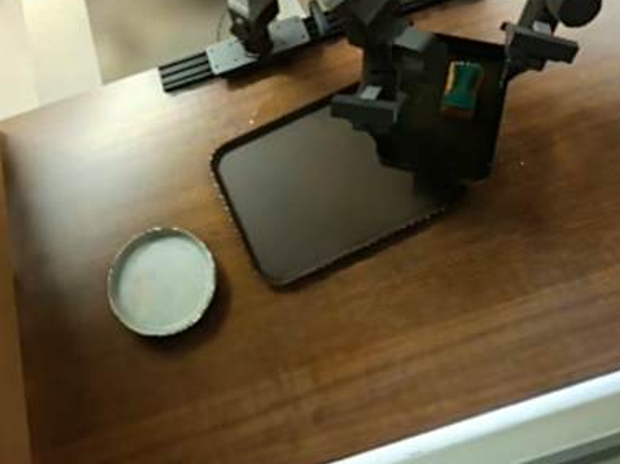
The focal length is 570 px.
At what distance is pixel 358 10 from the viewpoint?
2.406 ft

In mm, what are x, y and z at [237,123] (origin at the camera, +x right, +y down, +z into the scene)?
(-143, -212, 1098)

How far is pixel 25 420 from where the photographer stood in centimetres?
95.9

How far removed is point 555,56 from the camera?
80.3 centimetres

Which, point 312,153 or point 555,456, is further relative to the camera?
point 312,153

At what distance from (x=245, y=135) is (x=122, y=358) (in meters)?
0.45

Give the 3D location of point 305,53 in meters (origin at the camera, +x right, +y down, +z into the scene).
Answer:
(-0.009, -0.361, 1.132)

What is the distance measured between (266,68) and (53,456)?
31.10 inches

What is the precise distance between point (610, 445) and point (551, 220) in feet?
1.71

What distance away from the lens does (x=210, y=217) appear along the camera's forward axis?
104.4 centimetres

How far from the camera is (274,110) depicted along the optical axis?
1098 mm

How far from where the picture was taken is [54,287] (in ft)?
3.38

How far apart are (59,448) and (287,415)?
0.38 metres

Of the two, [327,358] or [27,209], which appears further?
[27,209]

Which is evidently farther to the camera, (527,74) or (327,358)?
(527,74)

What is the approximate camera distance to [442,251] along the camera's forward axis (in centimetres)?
98.5

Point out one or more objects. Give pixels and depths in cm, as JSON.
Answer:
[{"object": "plate", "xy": [151, 295], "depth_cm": 99.1}]

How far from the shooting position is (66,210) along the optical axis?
1.08 meters
